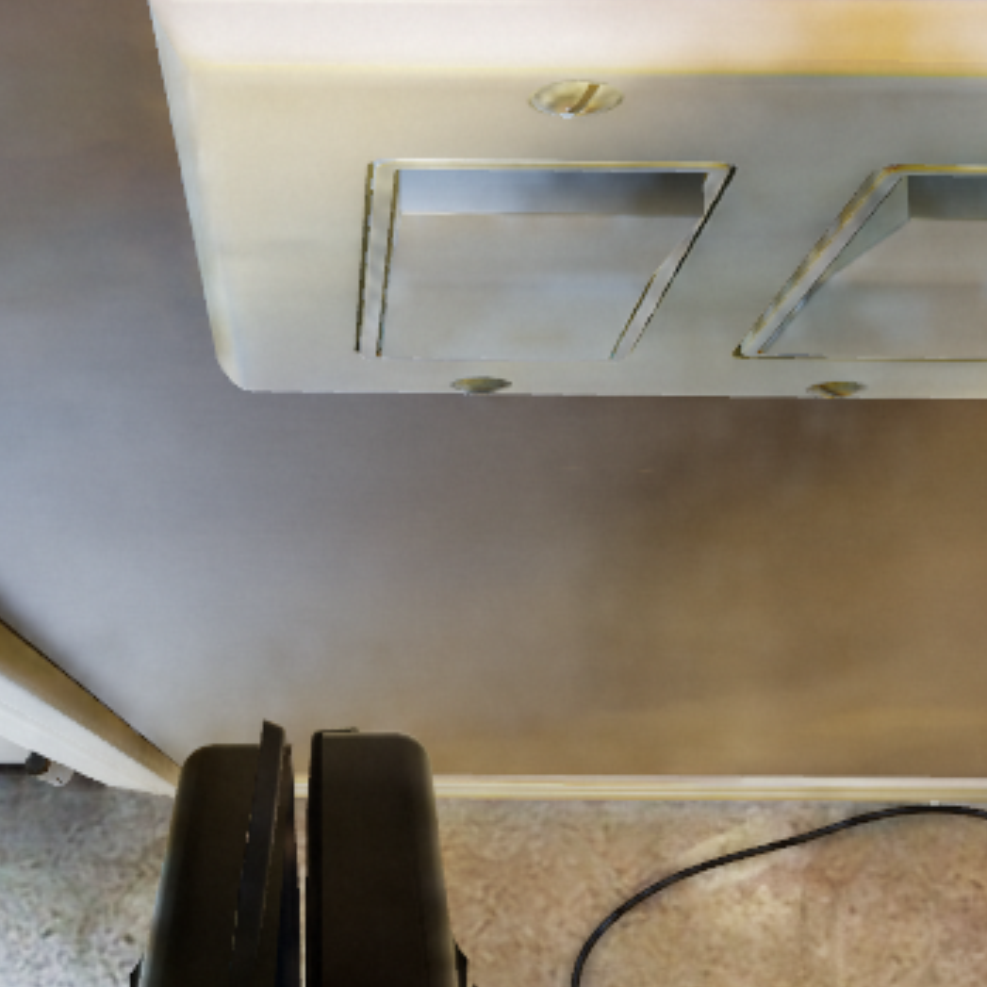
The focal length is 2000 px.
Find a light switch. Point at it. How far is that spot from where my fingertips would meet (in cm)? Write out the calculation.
Where the fingertips would meet: pixel (304, 895), depth ≈ 12.0 cm
Light switch: pixel (493, 292), depth ≈ 21.6 cm
Ahead = object depth − fingertip depth = 21.6 − 12.0 = 9.6 cm
Right of the fingertips ≈ 2.0 cm
Down from the fingertips ≈ -4.1 cm
Distance = √(ahead² + right² + down²) = √(9.6² + 2.0² + (-4.1)²) = 10.6 cm
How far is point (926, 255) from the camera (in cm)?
19.8
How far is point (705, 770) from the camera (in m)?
1.279
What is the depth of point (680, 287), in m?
0.217
